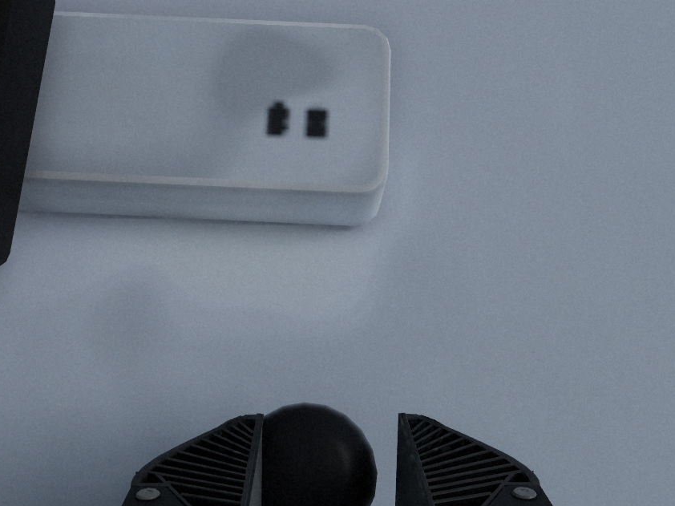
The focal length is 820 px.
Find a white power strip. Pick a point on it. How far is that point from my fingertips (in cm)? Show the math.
Where the fingertips would meet: pixel (308, 462), depth ~ 20.8 cm
White power strip: pixel (208, 99), depth ~ 26.6 cm
Ahead = object depth - fingertip depth = 26.6 - 20.8 = 5.8 cm
Right of the fingertips ~ -3.2 cm
Down from the fingertips ~ -10.3 cm
Total distance = sqrt(ahead**2 + right**2 + down**2) = sqrt(5.8**2 + (-3.2)**2 + (-10.3)**2) = 12.2 cm
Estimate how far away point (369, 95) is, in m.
0.267
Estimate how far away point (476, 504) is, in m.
0.159
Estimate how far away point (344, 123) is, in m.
0.264
